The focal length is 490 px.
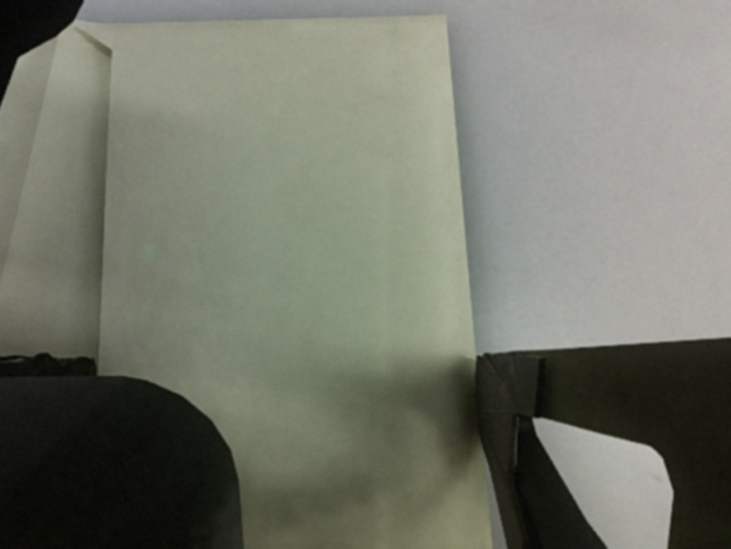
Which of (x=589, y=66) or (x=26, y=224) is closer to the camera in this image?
(x=26, y=224)

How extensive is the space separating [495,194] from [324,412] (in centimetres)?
7.3

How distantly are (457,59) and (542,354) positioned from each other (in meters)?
0.102

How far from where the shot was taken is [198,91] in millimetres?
128

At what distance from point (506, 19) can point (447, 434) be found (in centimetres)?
11.9

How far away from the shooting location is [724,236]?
130 mm

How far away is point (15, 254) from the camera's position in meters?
0.115

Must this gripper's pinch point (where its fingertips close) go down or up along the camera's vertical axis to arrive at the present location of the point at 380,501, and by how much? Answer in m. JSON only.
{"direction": "down", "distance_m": 0.021}

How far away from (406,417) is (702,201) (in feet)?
0.326

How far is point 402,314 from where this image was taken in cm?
10.9

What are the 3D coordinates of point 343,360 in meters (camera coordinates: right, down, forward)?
(-0.005, 0.018, 0.105)

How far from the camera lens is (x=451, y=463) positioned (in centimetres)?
10.0

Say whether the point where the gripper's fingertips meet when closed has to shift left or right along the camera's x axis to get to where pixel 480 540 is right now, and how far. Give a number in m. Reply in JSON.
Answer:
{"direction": "right", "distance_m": 0.039}

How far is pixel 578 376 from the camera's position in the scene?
0.061 metres

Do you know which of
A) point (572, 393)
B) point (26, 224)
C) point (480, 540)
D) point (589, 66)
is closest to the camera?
point (572, 393)

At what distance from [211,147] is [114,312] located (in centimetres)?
4.6

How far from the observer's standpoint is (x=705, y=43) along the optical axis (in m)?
0.145

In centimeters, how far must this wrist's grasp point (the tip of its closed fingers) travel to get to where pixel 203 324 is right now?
2.4

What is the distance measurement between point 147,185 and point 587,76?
4.87 inches

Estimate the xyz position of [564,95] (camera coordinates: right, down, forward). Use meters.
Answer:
(0.056, -0.050, 0.140)

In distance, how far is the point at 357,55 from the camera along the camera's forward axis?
13.2 cm

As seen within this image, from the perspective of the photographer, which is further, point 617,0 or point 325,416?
point 617,0

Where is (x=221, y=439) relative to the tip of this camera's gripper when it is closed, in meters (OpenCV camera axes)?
(0.009, -0.016, -0.080)

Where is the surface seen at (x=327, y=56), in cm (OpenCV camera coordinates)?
(-1.0, -5.8, 13.2)

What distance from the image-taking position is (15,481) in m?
0.016

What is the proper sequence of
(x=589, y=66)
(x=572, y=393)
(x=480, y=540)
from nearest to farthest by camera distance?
(x=572, y=393), (x=480, y=540), (x=589, y=66)

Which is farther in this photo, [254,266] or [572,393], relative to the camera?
[254,266]
